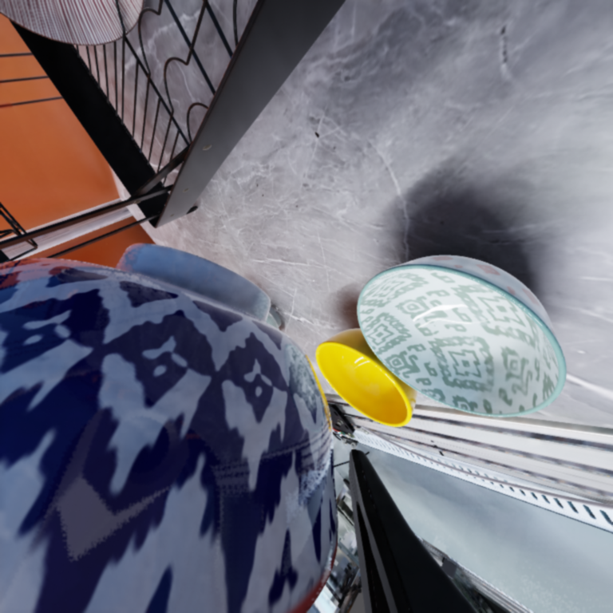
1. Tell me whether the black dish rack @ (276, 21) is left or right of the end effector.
The black dish rack? left.
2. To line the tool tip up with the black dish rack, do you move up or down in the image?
Camera frame says up.
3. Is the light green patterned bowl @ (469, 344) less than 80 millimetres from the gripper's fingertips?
no
